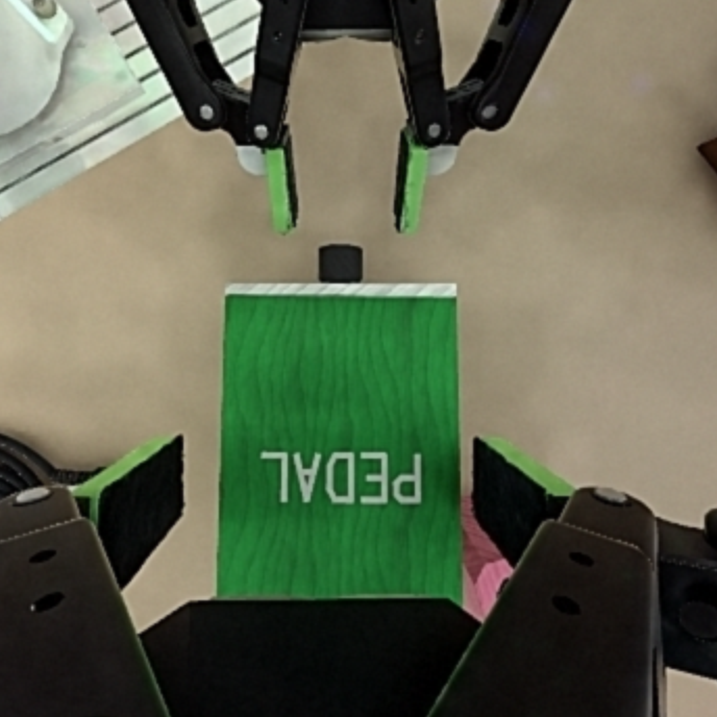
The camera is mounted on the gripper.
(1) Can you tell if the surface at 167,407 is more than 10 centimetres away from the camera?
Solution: Yes.
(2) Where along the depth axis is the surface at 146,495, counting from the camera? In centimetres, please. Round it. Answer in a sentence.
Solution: Measured from the camera, the surface at 146,495 is 9 centimetres away.
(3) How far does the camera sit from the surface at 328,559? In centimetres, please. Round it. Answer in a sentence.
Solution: The surface at 328,559 is at a depth of 12 centimetres.
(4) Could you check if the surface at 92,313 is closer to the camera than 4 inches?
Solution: No.
